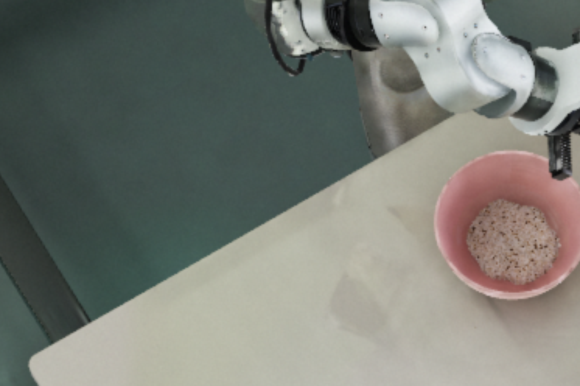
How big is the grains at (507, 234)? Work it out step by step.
Physical size: about 8.1 cm
Edges: (488, 205), (537, 278)
Size in pixels = sqrt((537 - 488)^2 + (278 - 205)^2) = 88 px
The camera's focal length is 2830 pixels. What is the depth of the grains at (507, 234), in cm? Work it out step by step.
Distance = focal length * physical size / size in pixels = 2830 * 8.1 / 88 = 260.5 cm
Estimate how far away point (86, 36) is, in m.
3.392
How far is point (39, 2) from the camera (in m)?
3.408
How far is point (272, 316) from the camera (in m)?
2.444
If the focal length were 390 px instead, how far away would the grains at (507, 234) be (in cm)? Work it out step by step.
Distance = focal length * physical size / size in pixels = 390 * 8.1 / 88 = 35.9 cm
